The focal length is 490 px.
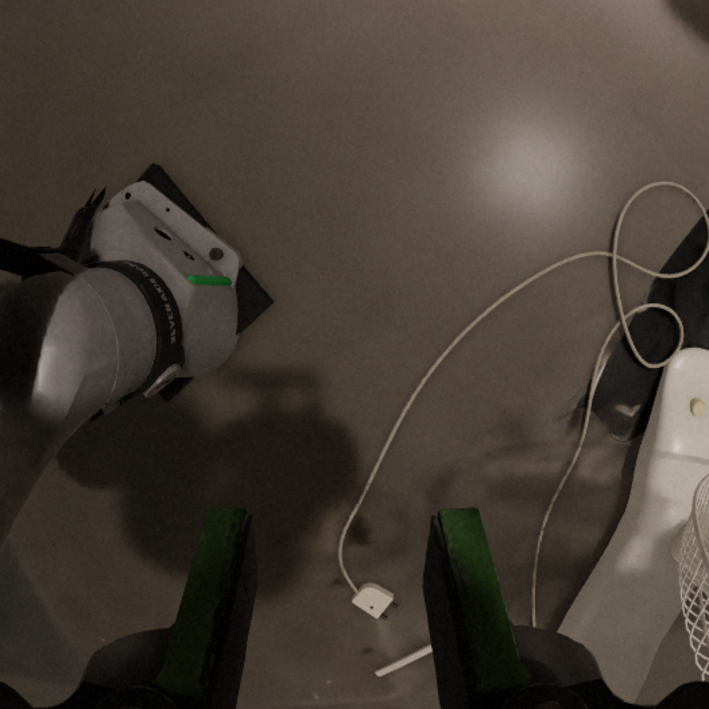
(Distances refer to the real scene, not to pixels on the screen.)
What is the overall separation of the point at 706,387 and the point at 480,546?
0.487 metres

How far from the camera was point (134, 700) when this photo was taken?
4.6cm

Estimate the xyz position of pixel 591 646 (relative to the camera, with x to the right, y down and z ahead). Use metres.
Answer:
(0.270, 0.338, 0.451)

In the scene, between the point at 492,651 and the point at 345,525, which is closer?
the point at 492,651

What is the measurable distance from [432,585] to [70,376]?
0.876 feet

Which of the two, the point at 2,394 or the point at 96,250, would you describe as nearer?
the point at 2,394

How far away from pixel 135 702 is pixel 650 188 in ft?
1.742

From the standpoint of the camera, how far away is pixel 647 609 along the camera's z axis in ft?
1.428

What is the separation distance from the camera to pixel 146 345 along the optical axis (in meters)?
0.346

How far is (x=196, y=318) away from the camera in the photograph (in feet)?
1.377

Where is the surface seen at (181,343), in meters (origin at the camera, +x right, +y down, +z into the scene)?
(-0.145, -0.008, 0.394)

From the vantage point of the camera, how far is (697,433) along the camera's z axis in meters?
0.403

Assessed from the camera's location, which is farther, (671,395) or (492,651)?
(671,395)

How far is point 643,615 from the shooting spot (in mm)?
437

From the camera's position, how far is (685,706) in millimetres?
41

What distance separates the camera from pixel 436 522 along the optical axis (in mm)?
82

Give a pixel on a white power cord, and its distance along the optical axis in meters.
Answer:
(375, 607), 0.542 meters

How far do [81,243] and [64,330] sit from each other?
0.513 ft
